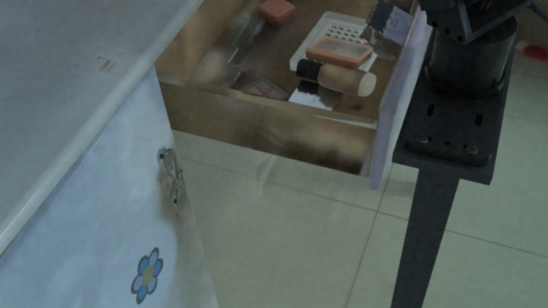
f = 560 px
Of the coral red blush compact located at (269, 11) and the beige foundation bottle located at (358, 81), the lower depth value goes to the beige foundation bottle.
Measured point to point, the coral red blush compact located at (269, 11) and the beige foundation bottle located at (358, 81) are 23.2 cm apart.
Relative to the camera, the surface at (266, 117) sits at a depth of 64.3 cm.
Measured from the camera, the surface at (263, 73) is 78.9 cm away.
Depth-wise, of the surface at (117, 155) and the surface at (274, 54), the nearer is the surface at (117, 155).
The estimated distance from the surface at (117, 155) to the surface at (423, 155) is 31.9 cm.
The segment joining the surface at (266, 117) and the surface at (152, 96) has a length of 13.1 cm.
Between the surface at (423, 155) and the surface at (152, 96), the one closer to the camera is the surface at (423, 155).
